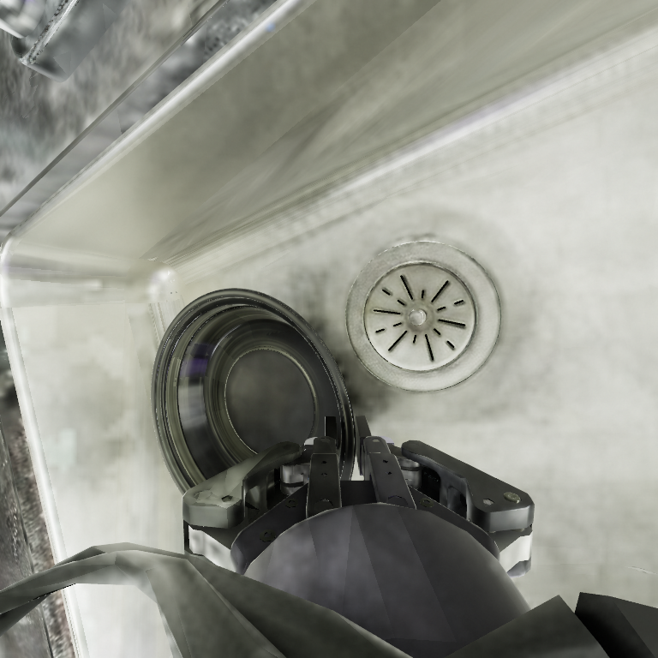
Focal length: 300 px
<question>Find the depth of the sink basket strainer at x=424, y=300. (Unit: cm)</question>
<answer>25.0 centimeters</answer>
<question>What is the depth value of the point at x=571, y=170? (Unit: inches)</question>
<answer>7.2 inches</answer>
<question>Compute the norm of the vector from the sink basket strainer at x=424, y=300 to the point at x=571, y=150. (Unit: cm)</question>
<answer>12.6 centimeters</answer>
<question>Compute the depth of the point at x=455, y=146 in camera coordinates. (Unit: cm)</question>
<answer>20.3 centimeters</answer>
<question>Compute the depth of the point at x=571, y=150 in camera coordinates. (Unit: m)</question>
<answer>0.182 meters</answer>
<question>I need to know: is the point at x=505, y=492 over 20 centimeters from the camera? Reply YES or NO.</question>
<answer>NO</answer>
